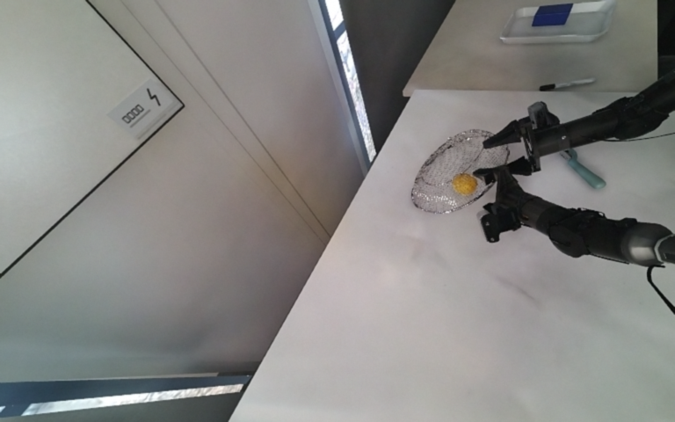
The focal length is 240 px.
[request] what is distance of the blue box seen at x=549, y=18 to the camera
[reply] 95.9cm or so.
[request] Determine whether the white tray seen at x=517, y=28 is positioned farther from the camera than the surface at x=47, y=127. Yes or no?
[reply] Yes.
[request] In this picture, how far from the camera is the teal peeler seen at x=598, y=184?
[reply] It's roughly 57.6cm from the lens.
[request] I'm wondering how far the teal peeler seen at x=598, y=184 is from the blue box seen at x=549, y=18.
[reply] I get 82.6cm.
[request] The surface at x=624, y=20 is further than the surface at x=414, y=381 by how much?
[reply] Around 36.9cm, I think.
